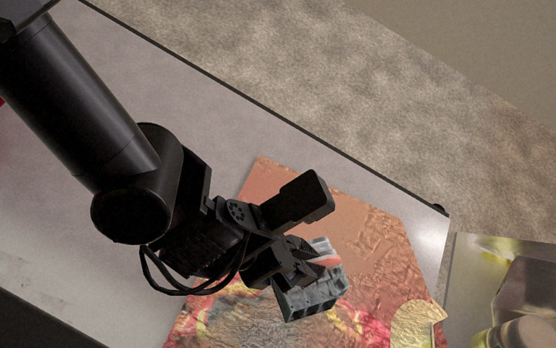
Of the two, the spot at x=286, y=229 and the spot at x=308, y=254, the farther is the spot at x=308, y=254.
From the lens, the spot at x=270, y=275 is about 644 mm away.
Seen from the camera, the spot at x=310, y=338 lies at a depth of 844 mm.
Of the spot at x=364, y=296 and the spot at x=33, y=15, the lower depth value goes to the spot at x=33, y=15.
The camera is separated from the spot at x=271, y=173 by 1012 mm.
